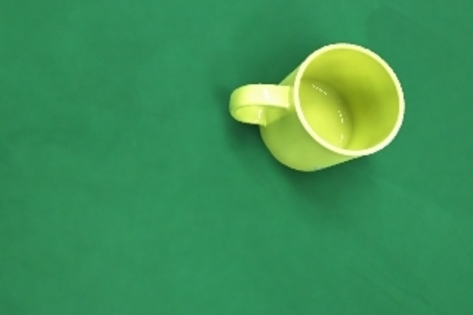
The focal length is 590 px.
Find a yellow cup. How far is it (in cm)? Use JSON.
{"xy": [356, 90], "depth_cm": 49.7}
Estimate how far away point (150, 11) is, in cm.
52.9
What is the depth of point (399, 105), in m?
0.438
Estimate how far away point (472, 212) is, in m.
0.525
